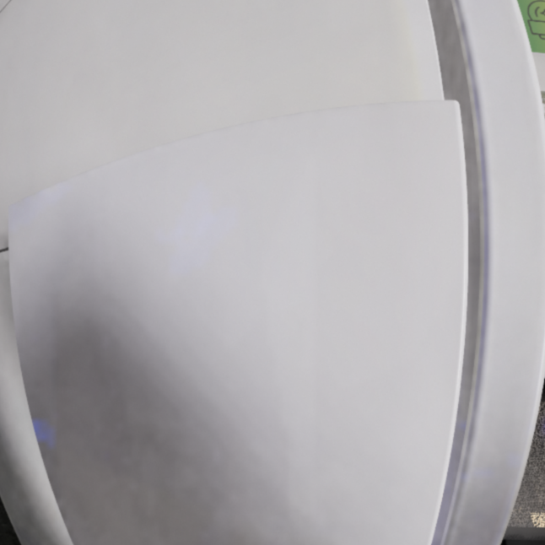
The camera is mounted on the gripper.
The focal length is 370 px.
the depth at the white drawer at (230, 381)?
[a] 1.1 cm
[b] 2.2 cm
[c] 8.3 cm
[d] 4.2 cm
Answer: [c] 8.3 cm
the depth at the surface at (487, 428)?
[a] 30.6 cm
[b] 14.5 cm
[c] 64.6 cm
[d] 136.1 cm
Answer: [b] 14.5 cm
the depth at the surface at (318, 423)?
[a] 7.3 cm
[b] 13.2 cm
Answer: [a] 7.3 cm
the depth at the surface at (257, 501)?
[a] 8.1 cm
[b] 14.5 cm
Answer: [a] 8.1 cm
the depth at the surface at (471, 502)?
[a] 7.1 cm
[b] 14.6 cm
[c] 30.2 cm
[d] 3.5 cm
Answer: [b] 14.6 cm
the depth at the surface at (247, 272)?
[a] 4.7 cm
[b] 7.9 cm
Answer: [b] 7.9 cm
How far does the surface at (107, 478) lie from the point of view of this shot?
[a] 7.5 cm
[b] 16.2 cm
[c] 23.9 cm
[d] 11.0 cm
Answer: [d] 11.0 cm
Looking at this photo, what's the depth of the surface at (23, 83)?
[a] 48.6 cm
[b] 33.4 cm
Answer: [b] 33.4 cm
